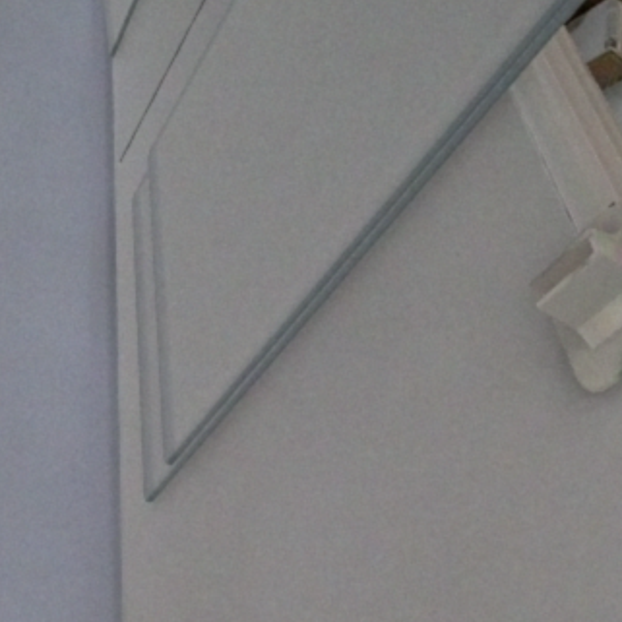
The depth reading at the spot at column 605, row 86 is 113.6 centimetres.
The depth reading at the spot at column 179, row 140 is 62.5 centimetres.
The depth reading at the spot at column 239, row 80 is 55.1 centimetres.
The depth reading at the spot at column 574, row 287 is 24.0 centimetres.
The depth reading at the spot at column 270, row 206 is 46.0 centimetres.
